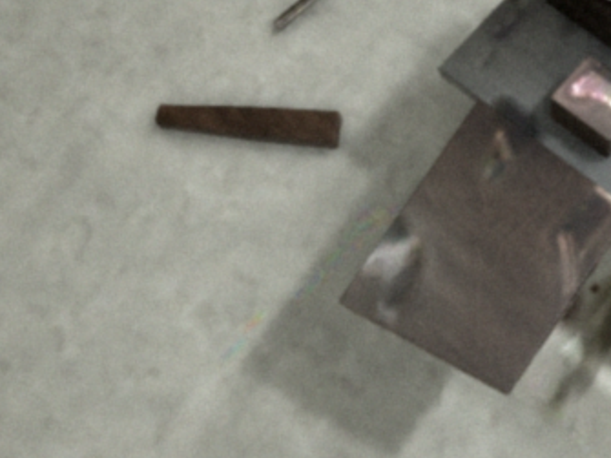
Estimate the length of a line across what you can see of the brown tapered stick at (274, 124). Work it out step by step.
True span ≈ 21.1 cm
Edge pixels: (157, 112), (340, 131)
Span in pixels = sqrt((340 - 157)^2 + (131 - 112)^2) = 184 px
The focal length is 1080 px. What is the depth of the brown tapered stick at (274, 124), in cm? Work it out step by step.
Distance from the camera = focal length * true span / span in pixels = 1080 * 21.1 / 184 = 123.8 cm
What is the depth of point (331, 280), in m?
1.122
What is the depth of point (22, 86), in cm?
129.1
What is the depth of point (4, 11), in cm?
134.2
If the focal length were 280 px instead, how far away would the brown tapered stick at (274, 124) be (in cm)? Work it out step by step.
Distance from the camera = focal length * true span / span in pixels = 280 * 21.1 / 184 = 32.1 cm
